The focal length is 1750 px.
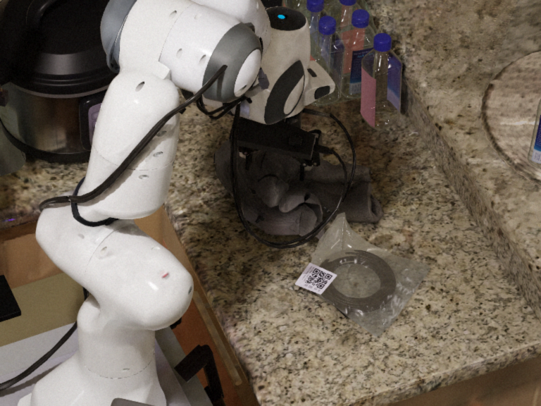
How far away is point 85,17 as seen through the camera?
2922 mm

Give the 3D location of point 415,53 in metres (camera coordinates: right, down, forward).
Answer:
(0.255, -0.263, 3.091)

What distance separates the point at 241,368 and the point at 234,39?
0.727m

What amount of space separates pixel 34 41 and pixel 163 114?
2.409 ft

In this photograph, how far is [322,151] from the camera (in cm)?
272.9

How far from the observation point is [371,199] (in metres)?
2.992

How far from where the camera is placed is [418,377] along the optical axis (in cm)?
275.4

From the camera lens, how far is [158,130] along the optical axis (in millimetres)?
2203

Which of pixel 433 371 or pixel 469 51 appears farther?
pixel 469 51

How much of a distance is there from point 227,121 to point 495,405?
2.263 ft

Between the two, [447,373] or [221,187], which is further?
[221,187]

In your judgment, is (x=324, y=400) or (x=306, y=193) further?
(x=306, y=193)

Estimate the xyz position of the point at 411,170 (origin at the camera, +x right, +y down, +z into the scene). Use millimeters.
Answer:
(245, -57, 3060)

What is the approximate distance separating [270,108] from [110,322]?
0.439 metres

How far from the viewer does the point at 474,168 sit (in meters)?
2.910

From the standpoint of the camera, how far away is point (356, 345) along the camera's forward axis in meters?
2.794

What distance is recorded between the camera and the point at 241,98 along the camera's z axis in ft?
7.776
